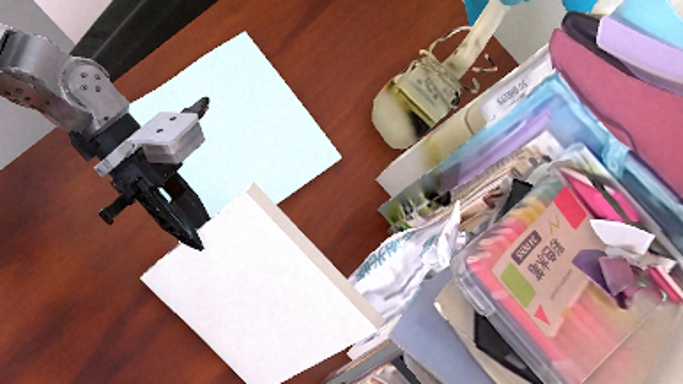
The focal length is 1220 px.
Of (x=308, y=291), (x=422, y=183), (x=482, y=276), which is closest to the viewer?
(x=482, y=276)

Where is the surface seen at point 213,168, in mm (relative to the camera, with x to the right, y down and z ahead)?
(-139, -25, 1317)

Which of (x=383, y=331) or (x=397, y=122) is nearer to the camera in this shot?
(x=383, y=331)

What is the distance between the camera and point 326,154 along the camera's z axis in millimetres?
1402

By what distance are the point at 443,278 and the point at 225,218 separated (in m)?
0.203

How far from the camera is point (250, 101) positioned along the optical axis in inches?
54.28

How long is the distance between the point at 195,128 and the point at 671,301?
465mm

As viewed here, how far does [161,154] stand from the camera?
1.064 metres

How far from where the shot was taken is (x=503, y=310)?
101.7 centimetres

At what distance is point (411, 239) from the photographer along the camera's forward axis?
3.836ft

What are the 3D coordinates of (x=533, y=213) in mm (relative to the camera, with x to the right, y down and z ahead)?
(174, 19, 1100)

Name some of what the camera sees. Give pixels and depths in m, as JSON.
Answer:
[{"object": "white rectangular slab", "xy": [273, 284], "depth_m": 1.114}]

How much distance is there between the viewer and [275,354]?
1.184 metres

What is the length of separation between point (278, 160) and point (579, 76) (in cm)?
37.7

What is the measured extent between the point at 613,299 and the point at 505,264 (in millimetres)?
119

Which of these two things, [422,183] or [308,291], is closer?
[308,291]

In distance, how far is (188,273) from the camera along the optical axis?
1.179 meters

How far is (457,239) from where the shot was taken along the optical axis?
1.087 metres
